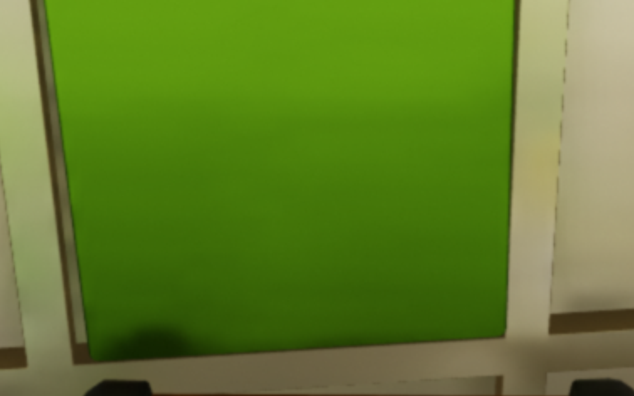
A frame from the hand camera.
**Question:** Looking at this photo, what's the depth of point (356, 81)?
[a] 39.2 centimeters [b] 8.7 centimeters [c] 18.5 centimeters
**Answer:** b

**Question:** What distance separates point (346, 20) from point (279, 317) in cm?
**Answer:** 1.9 centimeters.

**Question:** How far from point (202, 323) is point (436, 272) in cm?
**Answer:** 1.4 centimeters.

